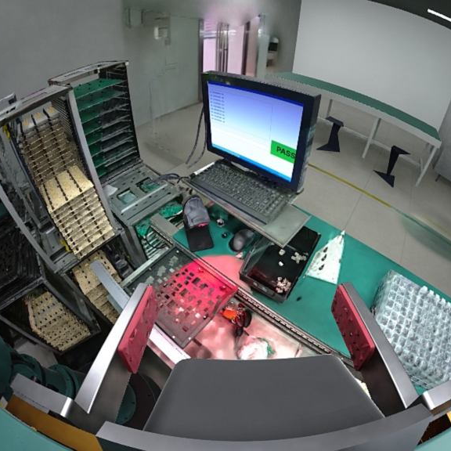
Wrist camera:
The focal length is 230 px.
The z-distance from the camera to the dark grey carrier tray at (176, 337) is 55.2cm.
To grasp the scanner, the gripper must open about 7.5cm.
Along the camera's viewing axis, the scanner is 77.5cm out.
